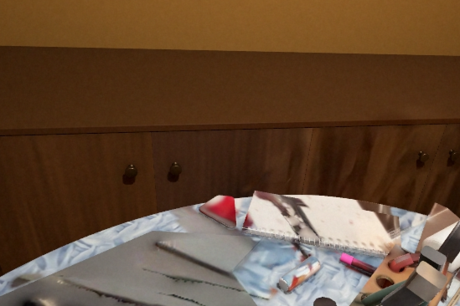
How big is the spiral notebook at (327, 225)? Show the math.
Actual size ≈ 25.3 cm
Edge pixels: (247, 211), (400, 238)
Size in pixels = √((400 - 247)² + (238 - 211)²) = 155 px
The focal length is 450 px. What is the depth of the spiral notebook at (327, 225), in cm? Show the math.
Distance = focal length × actual size / size in pixels = 450 × 25.3 / 155 = 73.5 cm
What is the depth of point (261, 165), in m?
1.26
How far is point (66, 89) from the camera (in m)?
1.18
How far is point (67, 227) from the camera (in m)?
1.22
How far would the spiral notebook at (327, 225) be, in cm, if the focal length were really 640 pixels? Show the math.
Distance = focal length × actual size / size in pixels = 640 × 25.3 / 155 = 104.5 cm
